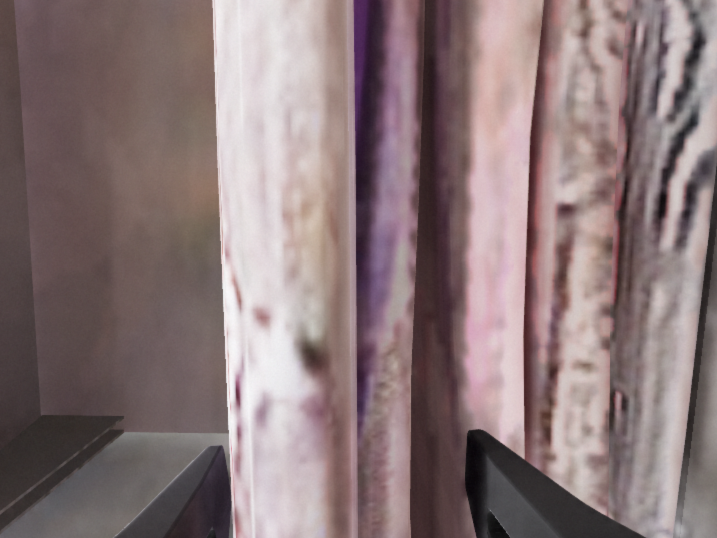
the surface at (562, 125) camera depth: 5.5 in
depth of the surface at (563, 19): 5.3 in
distance from camera to the surface at (550, 227): 5.6 in
the surface at (708, 207) distance from lens: 5.3 in
est. distance the surface at (708, 207) to the surface at (562, 125): 1.5 in
the surface at (255, 414) observed depth: 2.8 in
